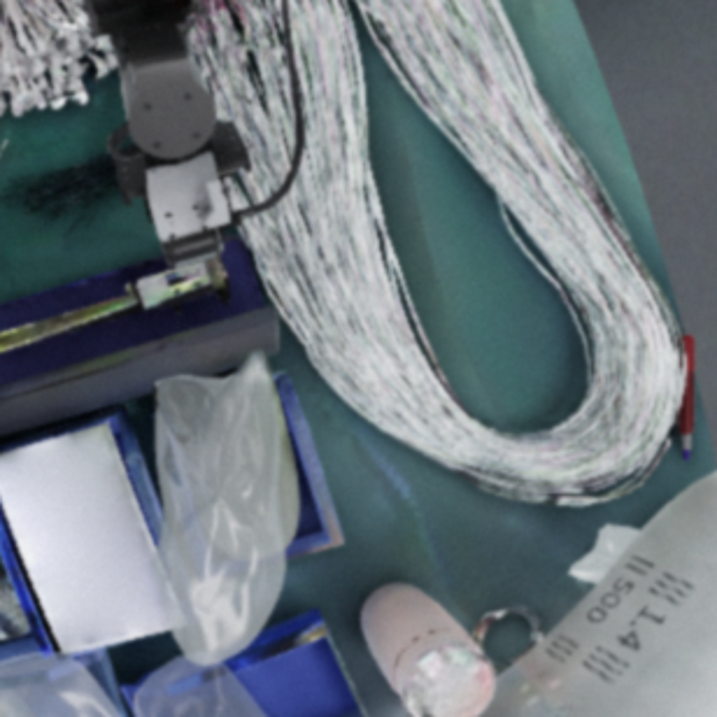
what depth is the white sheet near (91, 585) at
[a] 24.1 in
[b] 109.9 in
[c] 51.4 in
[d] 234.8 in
[a]

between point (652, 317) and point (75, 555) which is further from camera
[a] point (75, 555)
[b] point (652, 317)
[b]

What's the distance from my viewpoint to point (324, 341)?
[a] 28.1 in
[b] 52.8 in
[a]

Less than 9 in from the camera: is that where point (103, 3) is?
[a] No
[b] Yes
[a]

